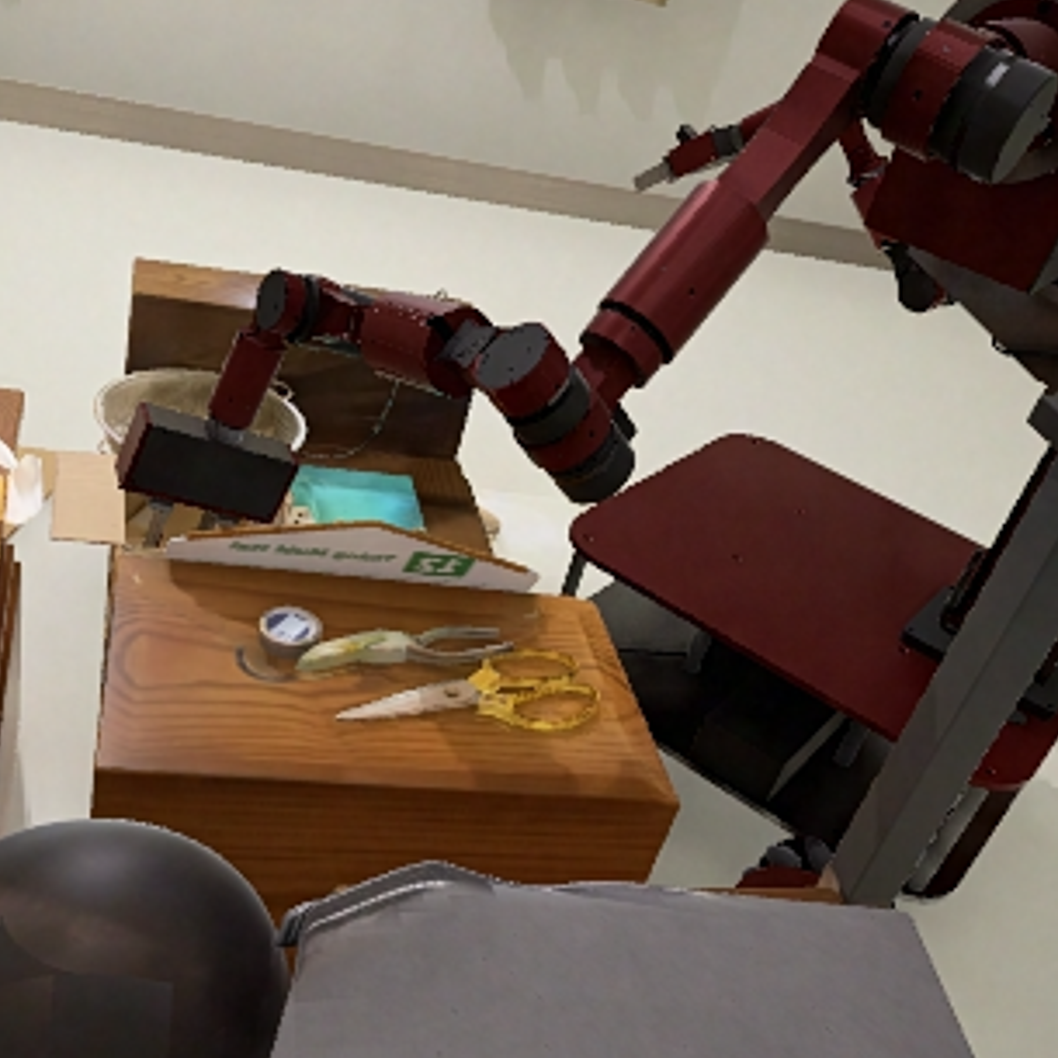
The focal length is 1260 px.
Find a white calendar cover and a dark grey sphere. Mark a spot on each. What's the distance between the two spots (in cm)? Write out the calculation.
White calendar cover: pixel (463, 567), depth ≈ 113.0 cm
Dark grey sphere: pixel (71, 1038), depth ≈ 68.4 cm
Offset across the image ≈ 37.1 cm
Depth offset = 113.0 − 68.4 = 44.6 cm
Total distance = √(offset across the image² + depth offset²) = √(37.1² + 44.6²) = 58.0 cm
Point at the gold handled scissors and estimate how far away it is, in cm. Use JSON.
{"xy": [463, 692], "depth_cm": 102.2}
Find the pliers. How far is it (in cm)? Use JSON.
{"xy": [393, 650], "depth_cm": 104.1}
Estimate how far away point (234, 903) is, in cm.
76.3
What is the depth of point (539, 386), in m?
0.909
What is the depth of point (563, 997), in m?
0.715
